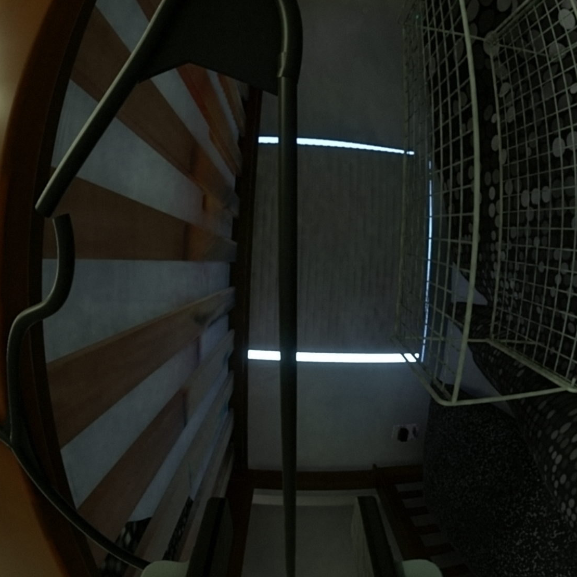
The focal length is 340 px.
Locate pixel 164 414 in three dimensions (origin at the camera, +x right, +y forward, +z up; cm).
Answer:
(-17.8, 44.8, -18.3)

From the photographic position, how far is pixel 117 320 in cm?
33.3

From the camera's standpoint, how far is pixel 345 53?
1.12 m

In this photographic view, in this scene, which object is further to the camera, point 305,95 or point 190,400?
point 305,95

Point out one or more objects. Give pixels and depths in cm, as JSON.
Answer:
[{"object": "black clothes hanger", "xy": [253, 10], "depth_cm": 7.6}, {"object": "white wire rack", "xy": [452, 401], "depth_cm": 30.6}]

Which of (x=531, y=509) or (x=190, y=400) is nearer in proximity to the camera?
(x=531, y=509)

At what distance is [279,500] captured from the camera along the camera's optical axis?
3.996 feet

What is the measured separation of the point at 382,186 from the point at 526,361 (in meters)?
0.88

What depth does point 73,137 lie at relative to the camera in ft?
0.72

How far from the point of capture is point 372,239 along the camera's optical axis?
3.811 ft

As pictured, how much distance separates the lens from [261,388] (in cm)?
121.4

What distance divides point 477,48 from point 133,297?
0.96 meters

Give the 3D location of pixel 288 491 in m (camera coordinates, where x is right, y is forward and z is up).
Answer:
(0.000, 0.117, -0.079)

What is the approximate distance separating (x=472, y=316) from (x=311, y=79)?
1.01 m

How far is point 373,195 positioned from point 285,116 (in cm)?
114.4

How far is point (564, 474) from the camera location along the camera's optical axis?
27.0cm

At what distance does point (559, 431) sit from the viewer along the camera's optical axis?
328 mm

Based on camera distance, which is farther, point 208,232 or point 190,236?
point 208,232
